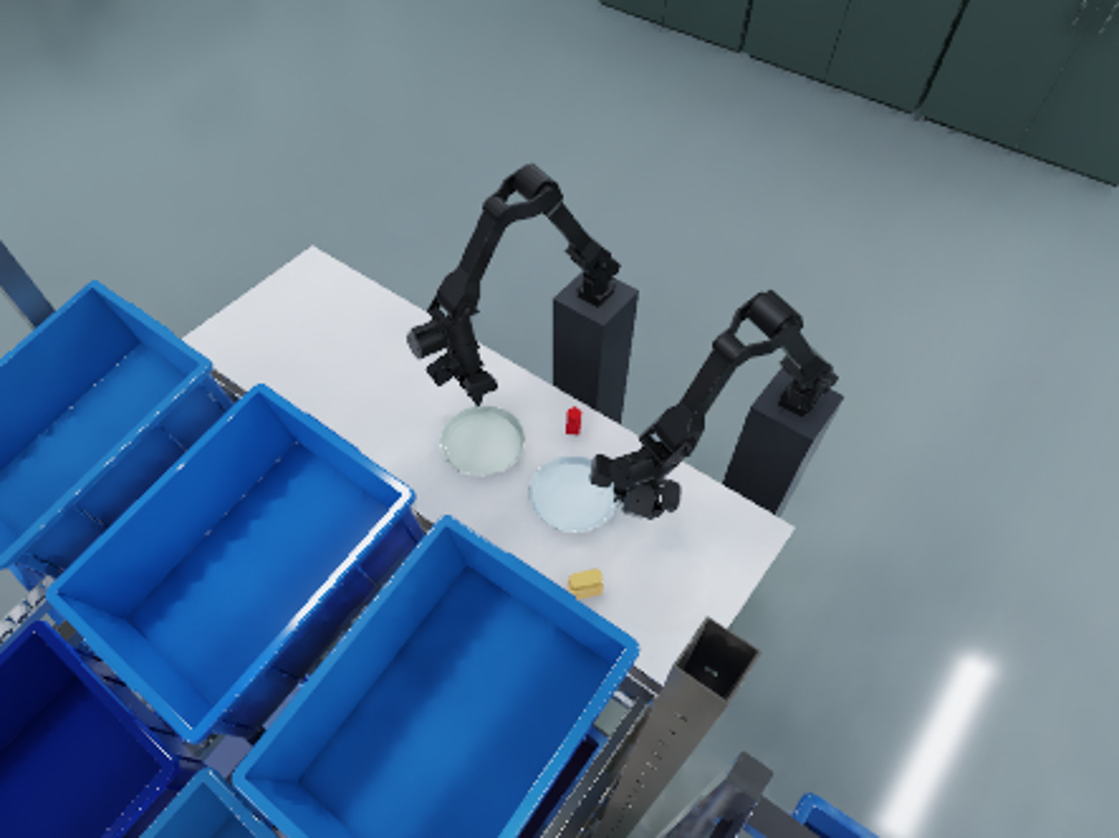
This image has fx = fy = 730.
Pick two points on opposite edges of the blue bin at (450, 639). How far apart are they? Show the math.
Actual span ≈ 36.0 cm
Edges: (328, 654), (537, 807)
Apparent span = √((537 − 328)² + (807 − 654)²) = 259 px
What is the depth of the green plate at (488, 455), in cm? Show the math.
Actual span ≈ 18.4 cm
Edges: (439, 441), (524, 441)
Apparent span = 524 − 439 = 85 px
Depth = focal length × actual span ÷ apparent span = 730 × 18.4 ÷ 85 = 158.0 cm
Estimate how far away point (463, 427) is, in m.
1.604
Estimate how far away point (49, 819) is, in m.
1.158
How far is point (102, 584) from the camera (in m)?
1.211
